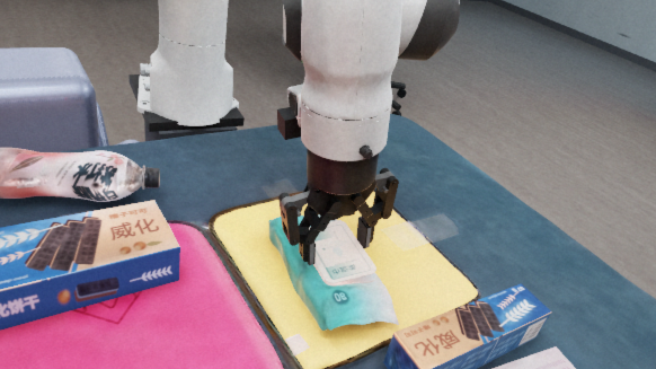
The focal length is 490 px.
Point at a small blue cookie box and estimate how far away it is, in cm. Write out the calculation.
Position in the image: (467, 339)
Endpoints: (453, 309), (482, 365)
Size in the image = √((482 - 453)² + (365 - 309)²) = 63 px
True size ≈ 7.1 cm
Distance from the camera = focal length × true size / size in the image = 490 × 7.1 / 63 = 55.2 cm
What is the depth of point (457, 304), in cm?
62.7
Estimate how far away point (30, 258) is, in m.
0.487
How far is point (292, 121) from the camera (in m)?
0.524
